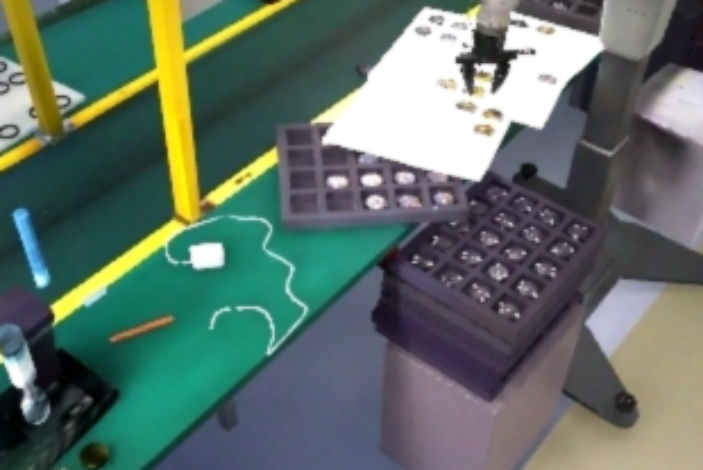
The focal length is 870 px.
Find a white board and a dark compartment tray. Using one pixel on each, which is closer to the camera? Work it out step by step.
White board: at (384, 126), depth: about 205.2 cm
Dark compartment tray: at (493, 341), depth: about 186.2 cm
Compare the depths: 186.2 < 205.2
Answer: dark compartment tray
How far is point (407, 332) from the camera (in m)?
2.048
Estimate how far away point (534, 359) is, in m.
2.096
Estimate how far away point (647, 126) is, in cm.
291.7
